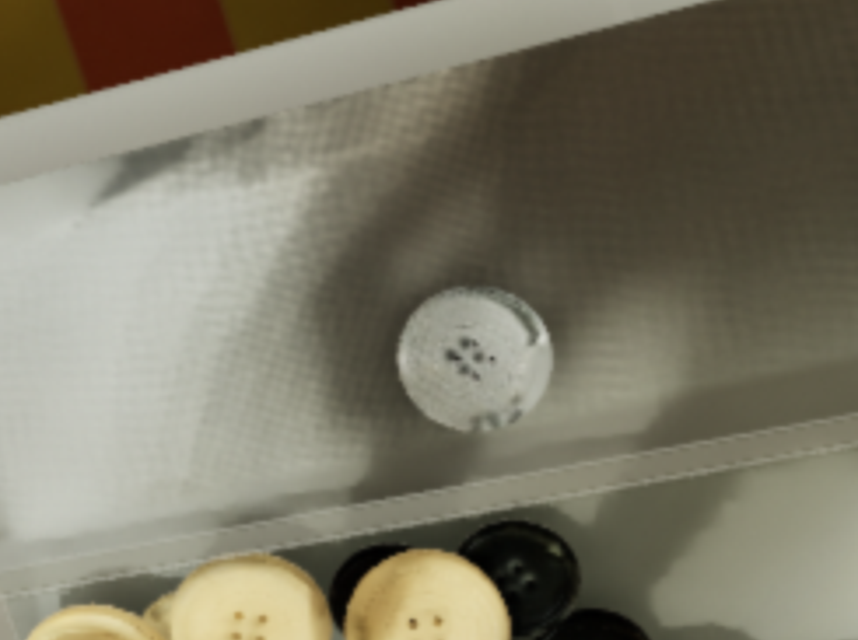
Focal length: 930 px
Do you know how wide the large gray button at column 450, row 313 is?
Options: 1.3cm | 2.7cm
-> 2.7cm
